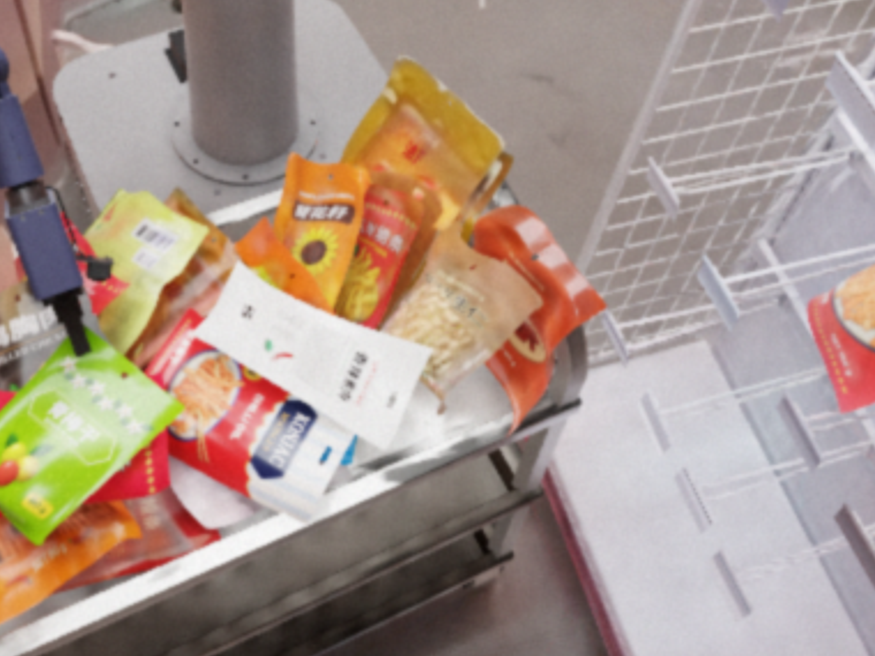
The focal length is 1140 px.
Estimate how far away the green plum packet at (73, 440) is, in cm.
116.8
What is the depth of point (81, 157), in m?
1.86
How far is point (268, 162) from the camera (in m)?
1.88
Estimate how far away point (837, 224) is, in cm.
155.6
